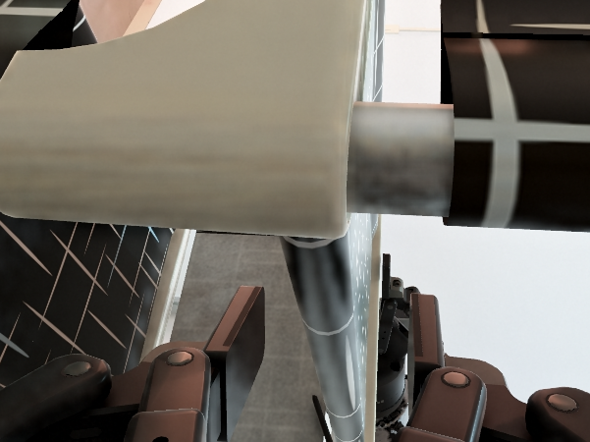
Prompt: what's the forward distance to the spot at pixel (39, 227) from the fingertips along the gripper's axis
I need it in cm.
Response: 15.2 cm

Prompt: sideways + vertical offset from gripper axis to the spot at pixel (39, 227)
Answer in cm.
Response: left 18.4 cm, down 3.0 cm

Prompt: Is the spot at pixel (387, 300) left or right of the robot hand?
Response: right

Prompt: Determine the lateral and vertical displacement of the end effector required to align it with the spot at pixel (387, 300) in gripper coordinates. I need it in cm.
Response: right 1.1 cm, down 15.8 cm

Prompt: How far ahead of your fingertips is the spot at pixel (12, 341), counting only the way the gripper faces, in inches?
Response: 4.6 in

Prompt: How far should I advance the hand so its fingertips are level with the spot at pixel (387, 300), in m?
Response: 0.348 m

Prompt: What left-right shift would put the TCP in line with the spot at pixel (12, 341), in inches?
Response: left 7.2 in

